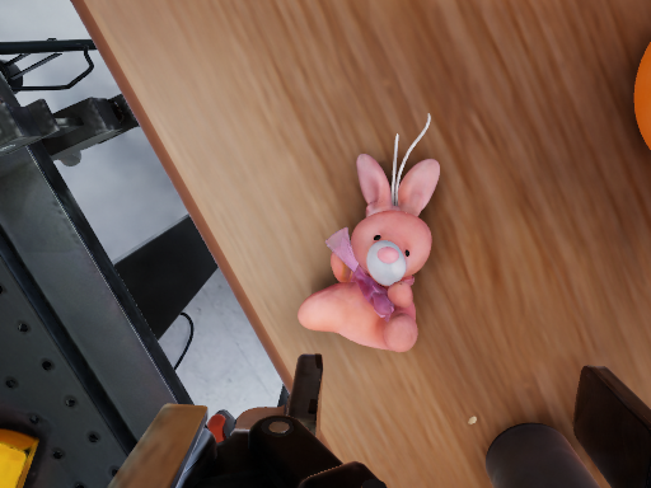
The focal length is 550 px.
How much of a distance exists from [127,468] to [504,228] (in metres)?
0.20

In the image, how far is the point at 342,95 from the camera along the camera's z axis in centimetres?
24.3

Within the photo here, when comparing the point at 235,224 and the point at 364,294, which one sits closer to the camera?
the point at 364,294

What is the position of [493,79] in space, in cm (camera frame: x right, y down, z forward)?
(7.3, -7.2, 23.9)

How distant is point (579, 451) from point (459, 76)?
194 mm

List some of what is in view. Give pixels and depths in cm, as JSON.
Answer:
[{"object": "pink plush toy", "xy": [351, 306], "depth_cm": 23.5}]

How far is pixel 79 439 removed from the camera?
0.32 meters

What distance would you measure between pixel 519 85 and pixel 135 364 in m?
0.26

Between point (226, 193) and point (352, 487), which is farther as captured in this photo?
point (226, 193)

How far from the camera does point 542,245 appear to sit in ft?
0.83

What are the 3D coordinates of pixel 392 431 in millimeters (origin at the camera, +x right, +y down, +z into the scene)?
(34, 95, 277)

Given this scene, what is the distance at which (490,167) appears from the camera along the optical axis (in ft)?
0.81

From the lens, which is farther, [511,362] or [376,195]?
[511,362]

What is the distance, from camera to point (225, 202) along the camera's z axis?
0.25 metres

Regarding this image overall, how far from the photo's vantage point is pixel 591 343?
263 mm

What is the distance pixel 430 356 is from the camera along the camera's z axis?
0.27 m

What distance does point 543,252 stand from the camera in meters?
0.26

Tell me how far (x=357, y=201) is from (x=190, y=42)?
10.2 cm
